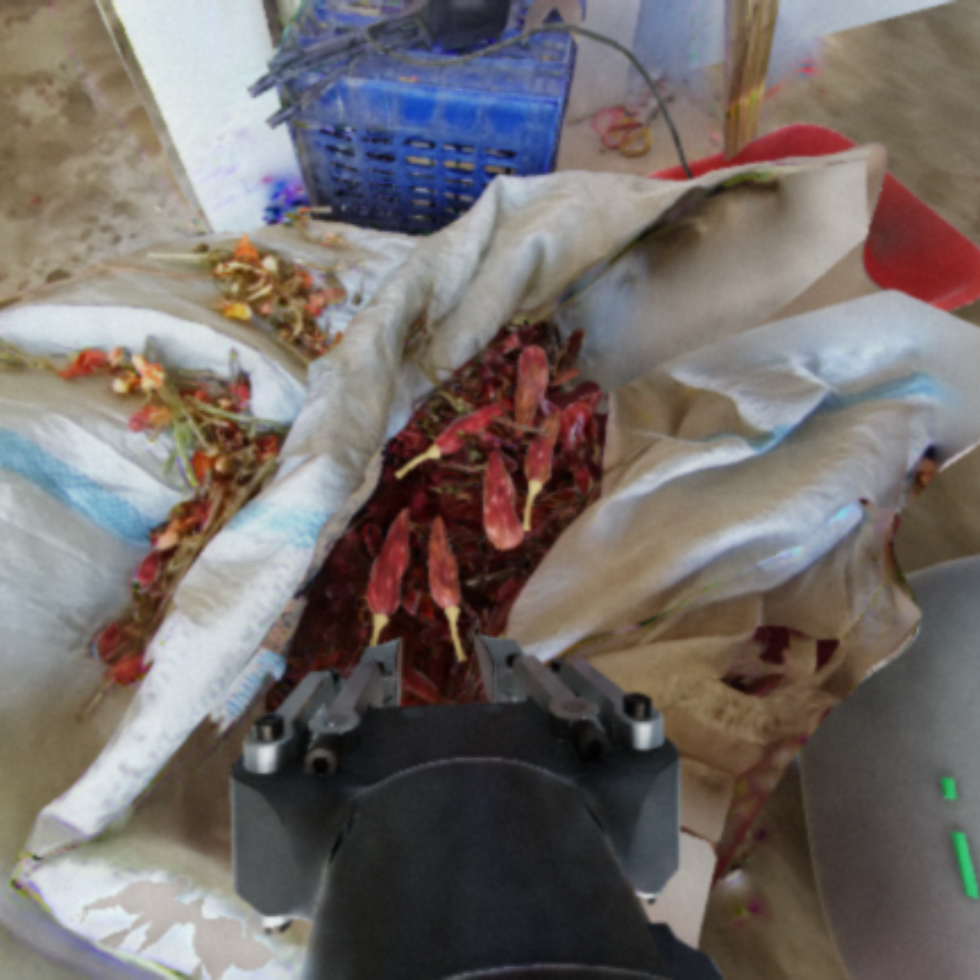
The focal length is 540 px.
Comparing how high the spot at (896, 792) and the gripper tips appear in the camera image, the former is lower.
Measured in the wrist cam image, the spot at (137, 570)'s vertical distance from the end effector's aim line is 11 mm up.
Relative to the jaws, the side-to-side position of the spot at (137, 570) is 181 mm left.
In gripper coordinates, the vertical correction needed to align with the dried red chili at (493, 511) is 45 mm up.
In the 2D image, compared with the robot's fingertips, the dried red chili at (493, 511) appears higher.
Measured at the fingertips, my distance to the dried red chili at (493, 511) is 152 mm.
